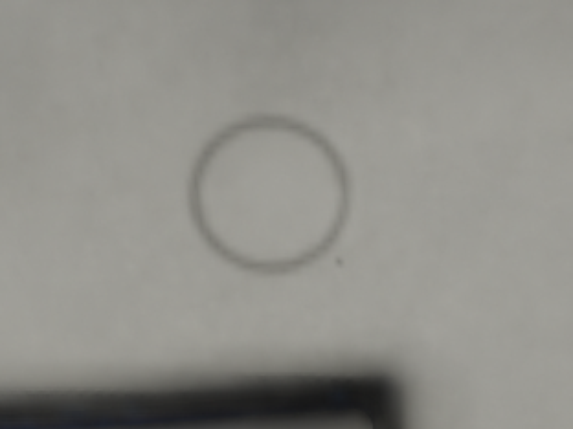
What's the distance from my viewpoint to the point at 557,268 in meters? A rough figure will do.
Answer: 0.13 m
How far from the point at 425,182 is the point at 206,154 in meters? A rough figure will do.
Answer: 0.02 m
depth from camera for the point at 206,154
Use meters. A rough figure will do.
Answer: 0.12 m
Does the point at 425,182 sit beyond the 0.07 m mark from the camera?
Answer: Yes
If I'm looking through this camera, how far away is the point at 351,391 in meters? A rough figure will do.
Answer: 0.13 m
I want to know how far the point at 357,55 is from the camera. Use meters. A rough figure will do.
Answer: 0.12 m
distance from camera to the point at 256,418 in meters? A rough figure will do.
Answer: 0.13 m
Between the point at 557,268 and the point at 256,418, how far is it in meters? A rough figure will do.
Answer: 0.03 m
